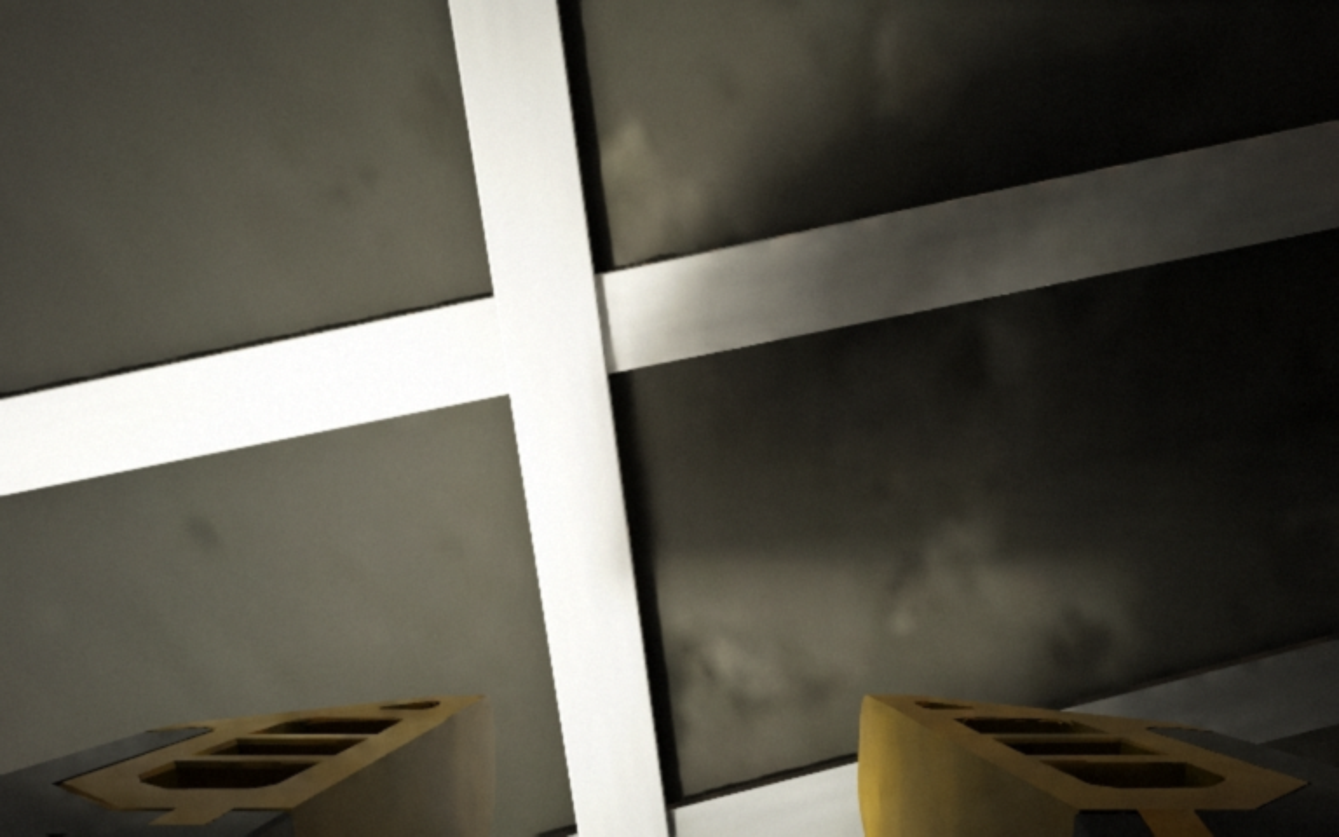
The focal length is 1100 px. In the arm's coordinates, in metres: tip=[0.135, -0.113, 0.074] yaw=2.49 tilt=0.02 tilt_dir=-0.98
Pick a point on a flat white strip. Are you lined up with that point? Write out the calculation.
Flat white strip: at (553, 215)
Going straight down, the gripper lands at: (680, 610)
Gap right in the picture ~ -0.018 m
Gap up in the picture ~ 0.059 m
Picture right, in the arm's axes = (cos(yaw), sin(yaw)) = (cos(2.49), sin(2.49)) = (-0.795, 0.606)
Picture up, in the arm's axes = (-sin(yaw), cos(yaw)) = (-0.606, -0.795)
Move = gap right * picture right + gap up * picture up = -0.018 * (-0.795, 0.606) + 0.059 * (-0.606, -0.795) = (-0.021, -0.058) m
Goal = tip + move = (0.135, -0.113) + (-0.021, -0.058) = (0.114, -0.171) m
Distance to move = sqrt((-0.021)**2 + (-0.058)**2) = 0.062 m
Lined up (within 0.02 m)? 0.062 >= 0.02, so no
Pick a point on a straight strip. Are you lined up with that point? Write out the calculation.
Straight strip: at (1148, 215)
Going straight down, the gripper lands at: (680, 610)
Gap right in the picture ~ 0.064 m
Gap up in the picture ~ 0.060 m
Picture right, in the arm's axes = (cos(yaw), sin(yaw)) = (cos(2.49), sin(2.49)) = (-0.795, 0.606)
Picture up, in the arm's axes = (-sin(yaw), cos(yaw)) = (-0.606, -0.795)
Move = gap right * picture right + gap up * picture up = 0.064 * (-0.795, 0.606) + 0.060 * (-0.606, -0.795) = (-0.087, -0.009) m
Goal = tip + move = (0.135, -0.113) + (-0.087, -0.009) = (0.048, -0.122) m
Distance to move = sqrt((-0.087)**2 + (-0.009)**2) = 0.087 m
Lined up (within 0.02 m)? 0.087 >= 0.02, so no
